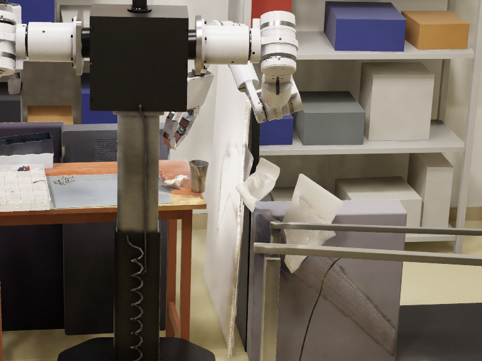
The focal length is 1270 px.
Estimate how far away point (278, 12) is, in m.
3.74
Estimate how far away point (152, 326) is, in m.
3.98
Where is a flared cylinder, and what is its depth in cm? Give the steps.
Pixel: (197, 185)
Endpoints: (198, 159), (198, 192)
Span in pixels = 192 - 159 = 33 px
Physical span ≈ 11.4 cm
Depth = focal length × physical span / span in pixels = 1270 × 11.4 / 33 = 438.7 cm
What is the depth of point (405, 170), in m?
6.01
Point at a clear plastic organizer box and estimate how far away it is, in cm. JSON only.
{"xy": [33, 194], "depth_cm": 414.9}
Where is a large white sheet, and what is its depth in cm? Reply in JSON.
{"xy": [221, 290], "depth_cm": 498.3}
